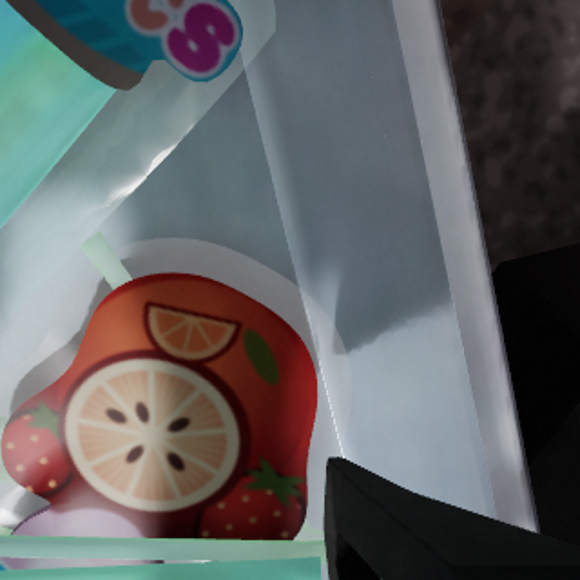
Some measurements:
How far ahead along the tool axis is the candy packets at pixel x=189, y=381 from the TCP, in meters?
0.024 m.
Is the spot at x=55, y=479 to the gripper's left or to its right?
Left.
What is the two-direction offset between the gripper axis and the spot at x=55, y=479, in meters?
Left by 0.016 m / down by 0.011 m.
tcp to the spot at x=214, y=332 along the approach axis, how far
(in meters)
0.026 m.
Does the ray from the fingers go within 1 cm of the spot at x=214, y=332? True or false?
False.
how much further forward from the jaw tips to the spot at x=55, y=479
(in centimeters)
2.2 cm.
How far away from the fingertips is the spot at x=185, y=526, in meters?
0.031 m.
